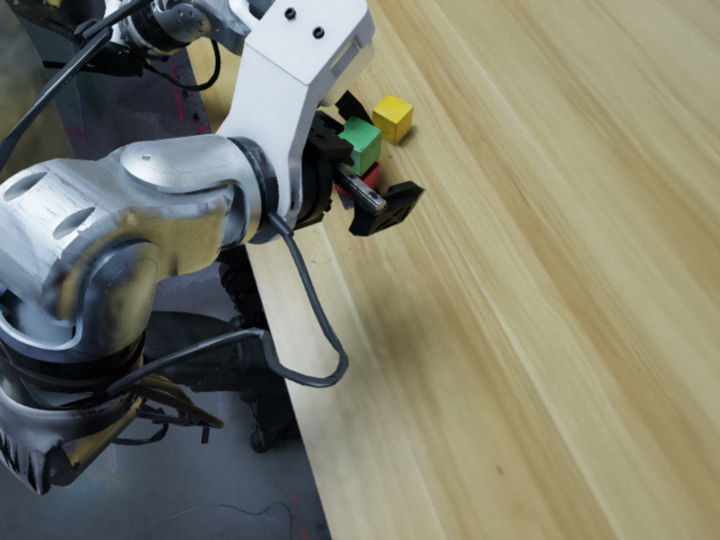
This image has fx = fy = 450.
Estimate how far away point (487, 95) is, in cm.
63.7
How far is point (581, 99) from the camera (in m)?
0.635
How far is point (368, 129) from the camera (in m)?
0.485
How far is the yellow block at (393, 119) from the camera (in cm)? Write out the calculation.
Actual size ≈ 5.4 cm
Edges: (377, 105), (407, 131)
Apparent size = √((407 − 377)² + (131 − 105)²) = 40 px
Distance from the camera = focal length × actual size / apparent size = 450 × 5.4 / 40 = 60.8 cm
